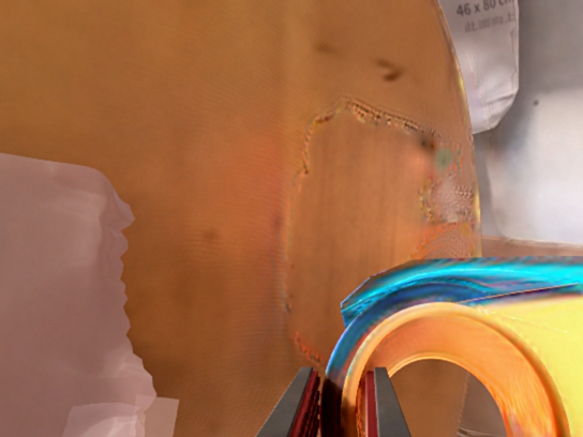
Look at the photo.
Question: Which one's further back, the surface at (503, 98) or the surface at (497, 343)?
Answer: surface at (503, 98)

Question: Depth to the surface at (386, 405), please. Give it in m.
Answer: 0.117

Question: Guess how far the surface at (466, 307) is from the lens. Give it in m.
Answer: 0.146

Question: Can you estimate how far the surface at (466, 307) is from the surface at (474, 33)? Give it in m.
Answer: 0.520

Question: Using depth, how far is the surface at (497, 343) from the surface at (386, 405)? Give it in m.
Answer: 0.059

